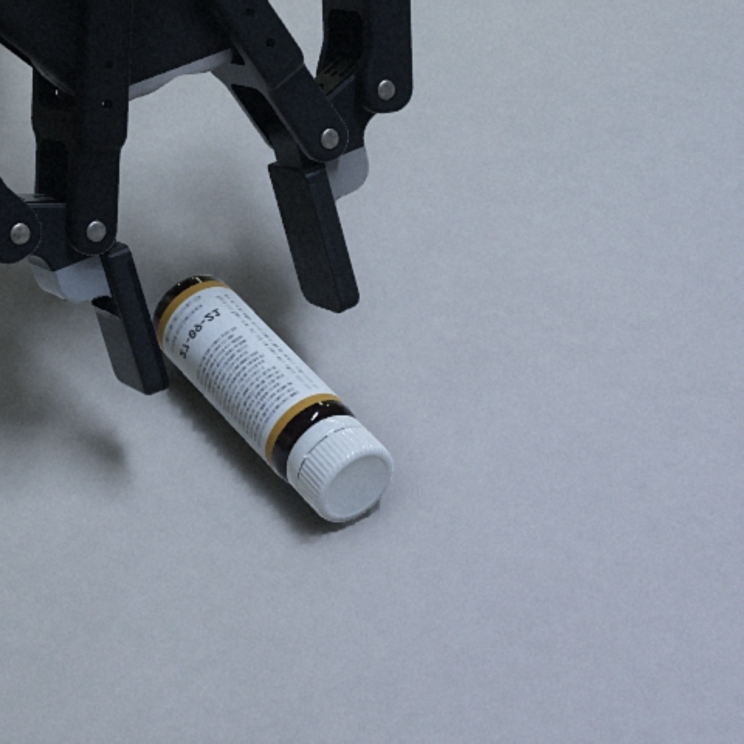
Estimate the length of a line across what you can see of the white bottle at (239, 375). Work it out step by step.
True span ≈ 2.4 cm
Edge pixels: (212, 403), (278, 337)
Span in pixels = √((278 - 212)² + (403 - 337)²) = 93 px
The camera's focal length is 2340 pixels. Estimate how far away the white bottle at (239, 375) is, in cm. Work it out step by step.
Depth = focal length · true span / span in pixels = 2340 · 2.4 / 93 = 60.4 cm
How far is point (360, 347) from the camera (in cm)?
61.9
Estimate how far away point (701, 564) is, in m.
0.558
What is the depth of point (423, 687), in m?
0.534
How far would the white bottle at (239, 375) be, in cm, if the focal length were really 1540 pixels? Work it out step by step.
Depth = focal length · true span / span in pixels = 1540 · 2.4 / 93 = 39.7 cm
